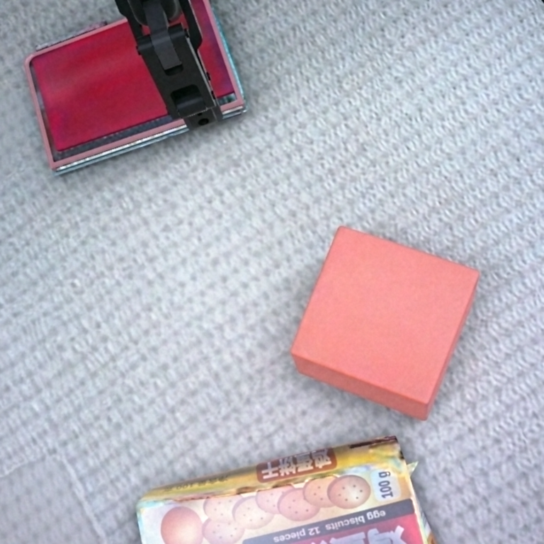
[request] How much is the distance from the salmon pink cube @ x=375, y=338 to point x=314, y=373, in cm? No need to be exact.
[reply] About 6 centimeters
[request] Distance of the salmon pink cube @ x=375, y=338 from the lens, in cm? No need to be exact.
[reply] About 53 centimeters
[request] I want to know how far point x=281, y=465 is from the camera. Answer in cm. No need to be exact.
[reply] About 58 centimeters
[request] How far from the camera would you say point x=168, y=63 is, in cm? No need to be exact.
[reply] About 54 centimeters
[request] Quick sanity check: point x=414, y=387 more than 30 centimeters out from the camera?
[reply] Yes
